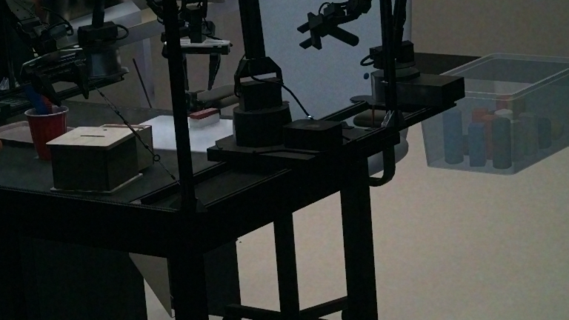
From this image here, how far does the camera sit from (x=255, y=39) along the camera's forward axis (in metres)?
4.150

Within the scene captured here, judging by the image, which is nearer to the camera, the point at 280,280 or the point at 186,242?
the point at 186,242

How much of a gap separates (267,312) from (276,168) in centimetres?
121.1

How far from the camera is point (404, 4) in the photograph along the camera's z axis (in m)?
4.517

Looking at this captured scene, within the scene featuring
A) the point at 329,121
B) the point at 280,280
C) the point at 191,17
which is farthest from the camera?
the point at 280,280

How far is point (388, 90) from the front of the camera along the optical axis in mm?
4363

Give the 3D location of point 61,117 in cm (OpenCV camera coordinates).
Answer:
(-50.1, -9.6, 434.0)

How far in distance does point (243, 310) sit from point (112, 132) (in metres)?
1.311

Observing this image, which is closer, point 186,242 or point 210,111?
point 186,242

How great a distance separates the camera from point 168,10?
3.694 metres

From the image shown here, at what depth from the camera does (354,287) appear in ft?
14.395

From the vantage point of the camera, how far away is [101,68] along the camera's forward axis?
16.780 feet

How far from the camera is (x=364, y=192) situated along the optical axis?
14.233 ft

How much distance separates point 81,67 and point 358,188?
2.213ft

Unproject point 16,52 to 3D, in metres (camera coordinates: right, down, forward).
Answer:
(-0.711, -0.284, 5.119)

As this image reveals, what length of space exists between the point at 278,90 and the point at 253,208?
33.6cm

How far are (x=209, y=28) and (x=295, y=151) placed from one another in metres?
0.577

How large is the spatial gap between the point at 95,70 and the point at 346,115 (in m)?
0.864

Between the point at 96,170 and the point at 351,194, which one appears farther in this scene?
the point at 351,194

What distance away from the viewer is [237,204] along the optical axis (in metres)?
3.910

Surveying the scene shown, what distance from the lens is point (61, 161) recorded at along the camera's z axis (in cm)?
406.5

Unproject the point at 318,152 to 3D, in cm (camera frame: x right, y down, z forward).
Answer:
(7.3, -1.5, 406.1)

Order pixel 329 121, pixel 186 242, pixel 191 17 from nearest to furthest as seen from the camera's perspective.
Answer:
1. pixel 186 242
2. pixel 329 121
3. pixel 191 17
